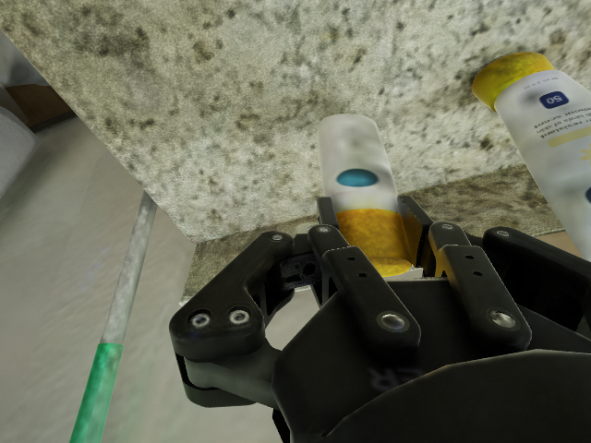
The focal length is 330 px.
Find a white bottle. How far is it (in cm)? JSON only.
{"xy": [353, 138], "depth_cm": 19.6}
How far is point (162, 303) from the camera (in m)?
0.355
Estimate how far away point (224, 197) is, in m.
0.327
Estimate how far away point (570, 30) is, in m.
0.215
